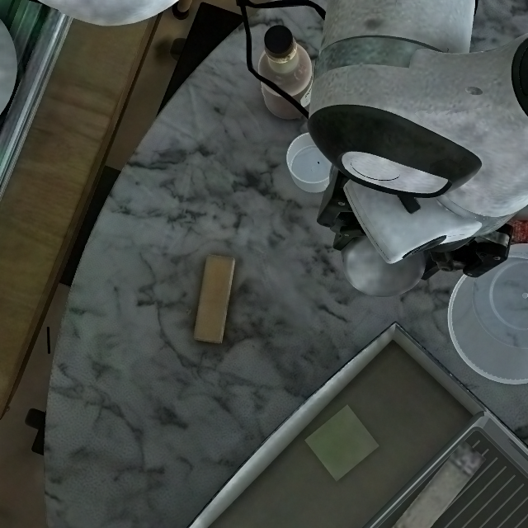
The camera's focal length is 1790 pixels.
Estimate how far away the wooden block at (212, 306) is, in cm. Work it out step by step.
True span ≈ 7.6 cm
Opposite edges: (207, 341), (221, 256)
Span in pixels = √((221 − 207)² + (341 − 256)²) = 86 px
Depth = focal length × true span ÷ span in pixels = 1790 × 7.6 ÷ 86 = 158.2 cm
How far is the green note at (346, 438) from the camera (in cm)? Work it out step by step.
True span ≈ 4.9 cm
Opposite edges: (320, 460), (363, 425)
Span in pixels = √((363 − 320)² + (460 − 425)²) = 55 px
Depth = focal length × true span ÷ span in pixels = 1790 × 4.9 ÷ 55 = 159.5 cm
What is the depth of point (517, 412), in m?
1.564
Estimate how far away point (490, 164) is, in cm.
112.4
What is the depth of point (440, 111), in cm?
109.3
